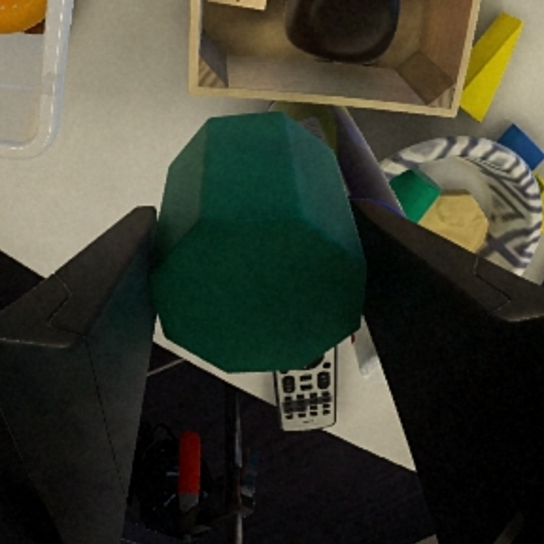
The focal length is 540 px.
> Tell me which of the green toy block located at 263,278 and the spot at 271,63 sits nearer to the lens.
the green toy block located at 263,278
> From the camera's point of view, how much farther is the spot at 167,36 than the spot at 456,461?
7.6 inches
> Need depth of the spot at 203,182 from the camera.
3.6 inches
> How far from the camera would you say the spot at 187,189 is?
3.8 inches
